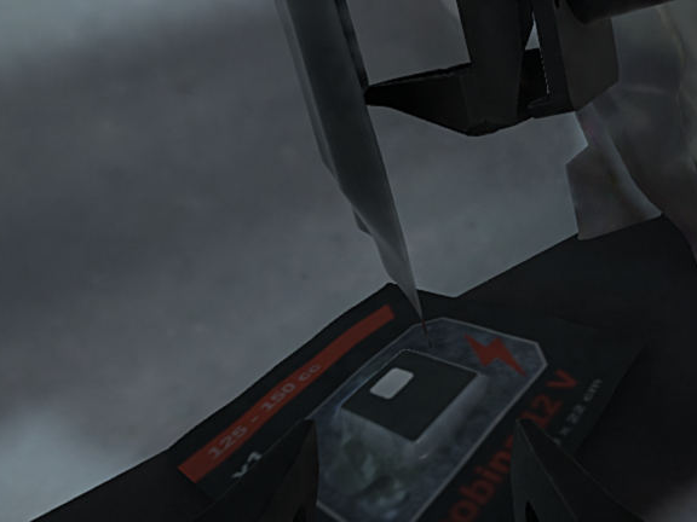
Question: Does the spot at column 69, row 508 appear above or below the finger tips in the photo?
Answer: below

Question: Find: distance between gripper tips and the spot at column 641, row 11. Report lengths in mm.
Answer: 379mm

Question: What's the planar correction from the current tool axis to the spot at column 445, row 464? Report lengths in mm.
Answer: 14mm to the right, 139mm down

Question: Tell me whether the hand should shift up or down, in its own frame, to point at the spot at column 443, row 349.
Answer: down

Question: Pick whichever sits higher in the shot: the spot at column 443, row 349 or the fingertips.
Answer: the spot at column 443, row 349

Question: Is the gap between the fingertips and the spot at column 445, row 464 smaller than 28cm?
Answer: yes

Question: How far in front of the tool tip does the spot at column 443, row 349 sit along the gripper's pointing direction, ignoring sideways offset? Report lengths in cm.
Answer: 22.7cm

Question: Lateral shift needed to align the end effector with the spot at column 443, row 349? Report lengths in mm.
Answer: 17mm to the right

